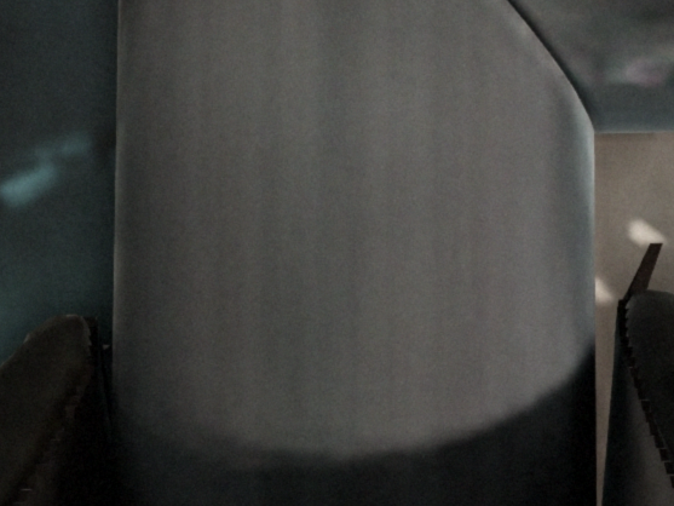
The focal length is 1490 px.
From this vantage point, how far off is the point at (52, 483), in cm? 7.7 centimetres
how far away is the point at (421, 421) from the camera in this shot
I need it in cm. 7.3 centimetres
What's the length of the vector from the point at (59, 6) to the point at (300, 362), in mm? 53 millimetres
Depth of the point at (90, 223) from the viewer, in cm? 11.6 centimetres
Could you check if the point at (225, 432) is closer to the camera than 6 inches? yes
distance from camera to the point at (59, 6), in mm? 117 millimetres
